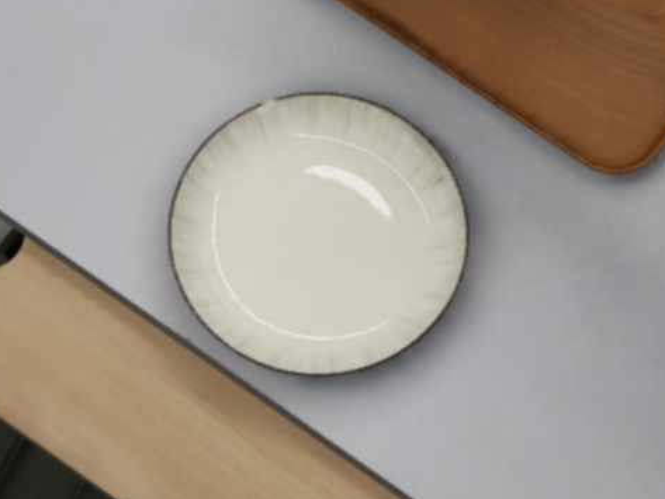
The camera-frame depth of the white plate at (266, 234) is 147 cm.
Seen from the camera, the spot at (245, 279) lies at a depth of 146 cm.
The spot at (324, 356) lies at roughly 144 cm from the camera.
